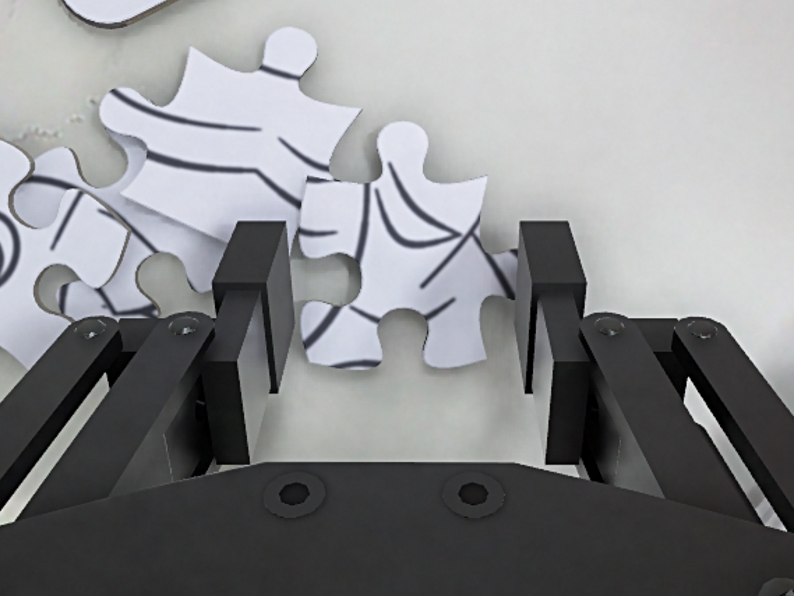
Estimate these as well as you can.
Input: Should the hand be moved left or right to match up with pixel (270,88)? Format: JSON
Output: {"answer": "left"}
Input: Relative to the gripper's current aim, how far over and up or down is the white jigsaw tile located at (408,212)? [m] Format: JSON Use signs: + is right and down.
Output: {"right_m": 0.000, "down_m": -0.006}
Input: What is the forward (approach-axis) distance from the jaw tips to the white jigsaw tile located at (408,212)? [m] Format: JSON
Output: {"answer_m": 0.009}
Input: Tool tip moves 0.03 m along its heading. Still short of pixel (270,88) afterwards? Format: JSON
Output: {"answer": false}
